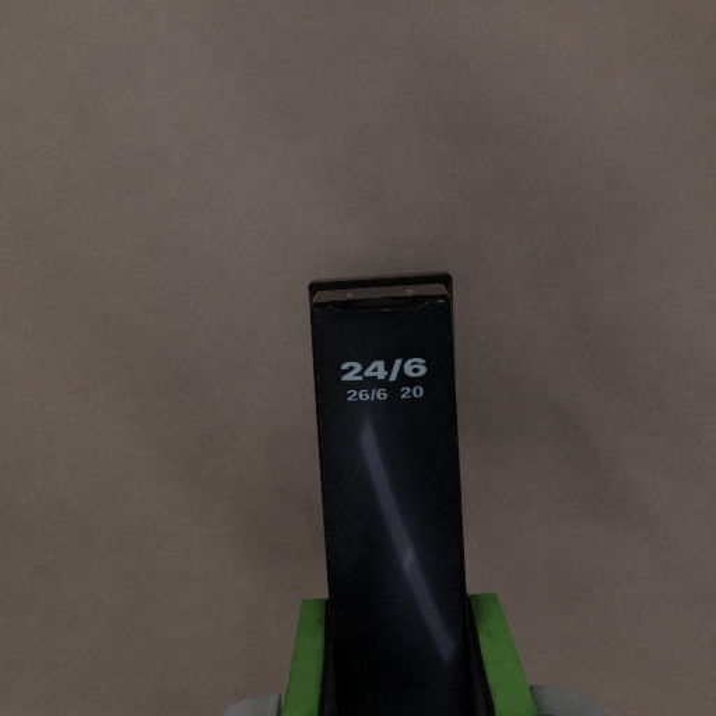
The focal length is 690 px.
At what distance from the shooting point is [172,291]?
0.220m

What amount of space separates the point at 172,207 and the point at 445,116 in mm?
87

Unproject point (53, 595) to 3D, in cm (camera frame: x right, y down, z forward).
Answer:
(-11.1, 8.7, 25.2)

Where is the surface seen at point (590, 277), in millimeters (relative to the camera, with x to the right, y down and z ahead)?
(73, -25, 216)

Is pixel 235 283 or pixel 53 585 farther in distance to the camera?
pixel 53 585

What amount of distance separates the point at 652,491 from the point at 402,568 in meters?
0.136

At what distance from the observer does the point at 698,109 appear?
0.663 ft

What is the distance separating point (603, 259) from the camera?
0.703 feet

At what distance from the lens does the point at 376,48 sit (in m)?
0.200

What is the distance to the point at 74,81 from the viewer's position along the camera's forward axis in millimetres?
204

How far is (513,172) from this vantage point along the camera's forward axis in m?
0.208

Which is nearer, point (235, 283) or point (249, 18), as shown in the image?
point (249, 18)

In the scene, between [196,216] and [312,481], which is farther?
[312,481]

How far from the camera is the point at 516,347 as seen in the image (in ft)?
0.730

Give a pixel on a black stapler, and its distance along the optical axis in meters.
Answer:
(378, 635), 0.136 meters

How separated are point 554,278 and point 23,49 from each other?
0.174 meters

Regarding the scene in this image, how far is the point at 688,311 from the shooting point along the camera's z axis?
0.218 metres

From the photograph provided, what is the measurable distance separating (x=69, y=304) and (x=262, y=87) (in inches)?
3.63
